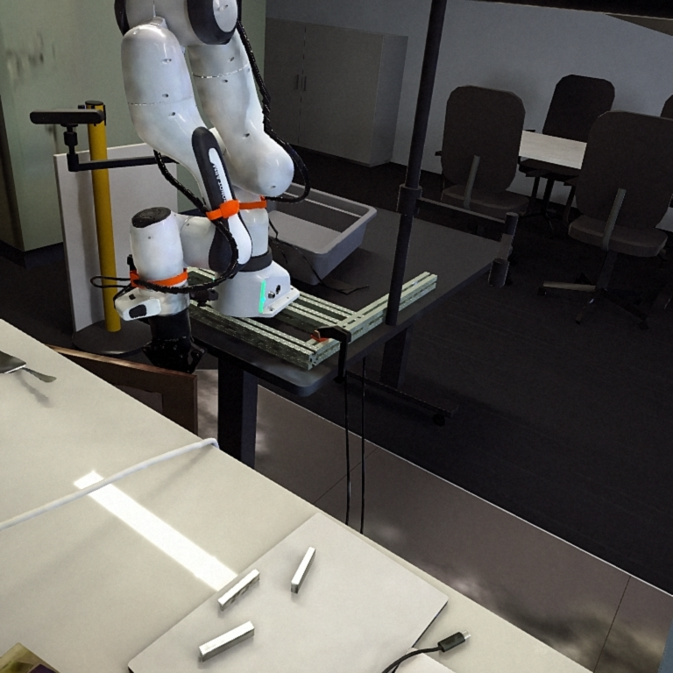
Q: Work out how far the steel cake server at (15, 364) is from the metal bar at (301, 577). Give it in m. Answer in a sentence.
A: From the steel cake server at (15, 364) to the metal bar at (301, 577) it is 0.66 meters.
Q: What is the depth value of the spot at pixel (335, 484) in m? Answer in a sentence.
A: The camera's distance to the spot at pixel (335, 484) comes out to 2.16 meters.
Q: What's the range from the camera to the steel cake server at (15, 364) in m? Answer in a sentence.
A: The steel cake server at (15, 364) sits 1.07 meters from the camera.
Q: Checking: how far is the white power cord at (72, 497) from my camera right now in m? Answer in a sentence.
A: From the lens, the white power cord at (72, 497) is about 0.72 meters away.
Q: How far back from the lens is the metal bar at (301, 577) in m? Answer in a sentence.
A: From the lens, the metal bar at (301, 577) is about 0.71 meters away.
